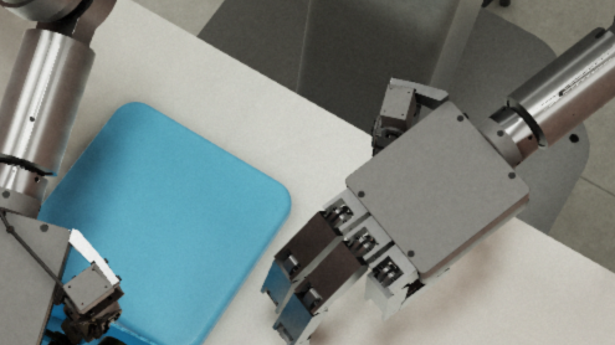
- pixel <429, 219> or pixel <149, 123> in front: pixel <429, 219>
- depth of pixel <52, 287>: 28.5 in
- depth at pixel <5, 24>: 42.4 in
- farthest of pixel <485, 11> and pixel <567, 338>: pixel <485, 11>
- pixel <185, 117> distance from viewpoint: 41.4 in
- est. distance pixel <52, 287> to pixel <567, 338>: 18.8 in
